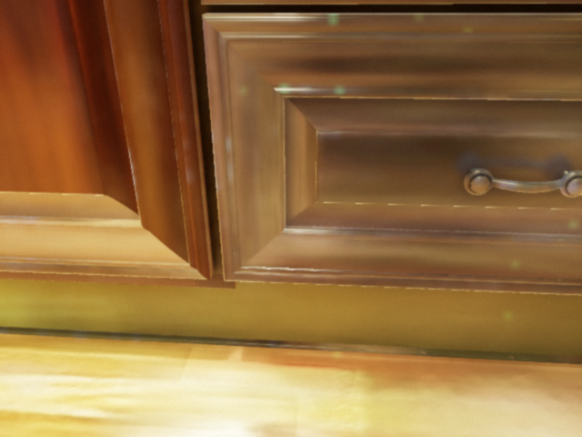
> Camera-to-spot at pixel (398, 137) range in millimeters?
413
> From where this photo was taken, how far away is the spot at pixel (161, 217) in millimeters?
466
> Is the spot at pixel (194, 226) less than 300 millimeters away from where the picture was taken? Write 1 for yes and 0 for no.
0
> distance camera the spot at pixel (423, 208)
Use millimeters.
446
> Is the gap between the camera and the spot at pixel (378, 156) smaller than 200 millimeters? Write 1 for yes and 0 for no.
0
